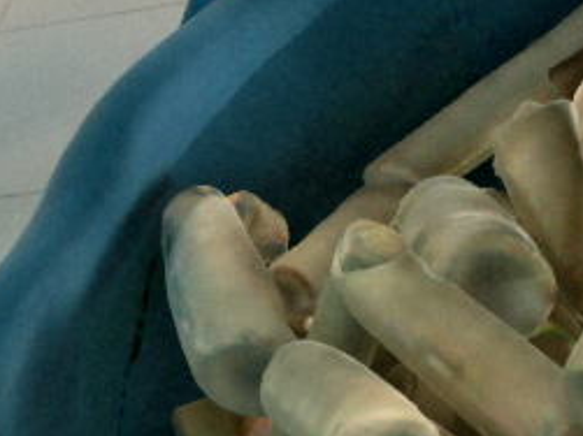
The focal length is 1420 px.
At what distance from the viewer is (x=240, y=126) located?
207 millimetres

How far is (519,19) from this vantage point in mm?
225

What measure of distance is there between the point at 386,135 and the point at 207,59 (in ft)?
0.119

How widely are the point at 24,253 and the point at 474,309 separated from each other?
0.063 metres

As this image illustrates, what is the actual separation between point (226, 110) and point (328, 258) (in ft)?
0.094

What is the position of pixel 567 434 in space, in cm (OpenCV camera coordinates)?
(2.9, 2.2, 14.8)

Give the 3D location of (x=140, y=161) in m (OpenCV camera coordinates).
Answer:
(-0.021, -0.008, 0.194)

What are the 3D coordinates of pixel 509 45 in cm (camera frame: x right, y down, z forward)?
(3.5, -2.8, 22.7)

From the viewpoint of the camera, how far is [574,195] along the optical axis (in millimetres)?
164

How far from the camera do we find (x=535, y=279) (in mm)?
158

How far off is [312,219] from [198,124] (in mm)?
28

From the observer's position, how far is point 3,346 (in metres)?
0.176

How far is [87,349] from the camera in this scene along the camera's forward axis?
0.187 m

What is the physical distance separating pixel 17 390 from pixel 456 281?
56 mm

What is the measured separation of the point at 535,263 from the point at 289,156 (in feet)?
0.215

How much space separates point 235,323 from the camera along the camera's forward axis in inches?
6.85

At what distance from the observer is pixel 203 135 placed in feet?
0.664

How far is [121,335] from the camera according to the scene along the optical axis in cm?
19.4
